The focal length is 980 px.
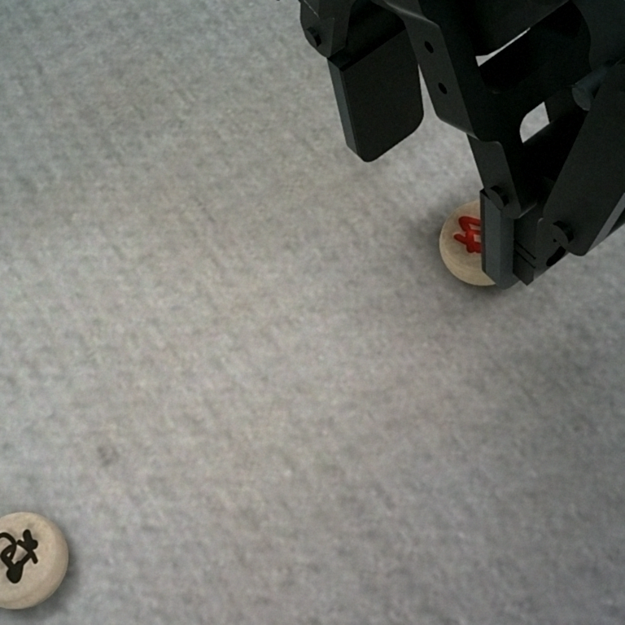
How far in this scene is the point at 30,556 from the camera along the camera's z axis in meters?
0.254

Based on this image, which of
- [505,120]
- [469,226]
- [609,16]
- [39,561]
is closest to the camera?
[609,16]

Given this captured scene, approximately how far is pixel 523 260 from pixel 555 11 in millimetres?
60

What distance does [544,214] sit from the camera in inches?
7.55

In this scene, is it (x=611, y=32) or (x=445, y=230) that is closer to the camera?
(x=611, y=32)

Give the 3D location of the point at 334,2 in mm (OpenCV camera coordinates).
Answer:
(5, -66, 211)

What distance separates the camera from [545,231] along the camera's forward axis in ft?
0.704

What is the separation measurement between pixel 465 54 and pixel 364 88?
0.244 feet

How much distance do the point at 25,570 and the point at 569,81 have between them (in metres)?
0.177

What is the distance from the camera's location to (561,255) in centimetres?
23.1

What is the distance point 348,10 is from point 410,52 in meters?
0.033

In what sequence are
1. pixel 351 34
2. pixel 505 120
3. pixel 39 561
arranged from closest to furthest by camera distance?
pixel 505 120 → pixel 351 34 → pixel 39 561

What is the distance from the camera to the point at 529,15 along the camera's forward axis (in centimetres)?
15.9

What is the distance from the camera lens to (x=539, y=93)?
0.187m

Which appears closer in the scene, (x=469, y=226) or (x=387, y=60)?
(x=387, y=60)

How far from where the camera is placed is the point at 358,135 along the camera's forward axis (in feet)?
0.844

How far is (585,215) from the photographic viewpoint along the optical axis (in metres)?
0.178

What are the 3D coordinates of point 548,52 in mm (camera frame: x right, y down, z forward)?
(45, -49, 187)

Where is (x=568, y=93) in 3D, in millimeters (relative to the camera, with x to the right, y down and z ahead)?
(51, -43, 195)

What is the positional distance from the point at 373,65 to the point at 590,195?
0.088m

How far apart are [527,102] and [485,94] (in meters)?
0.011

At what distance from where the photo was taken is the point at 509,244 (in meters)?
0.225

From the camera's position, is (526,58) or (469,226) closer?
(526,58)
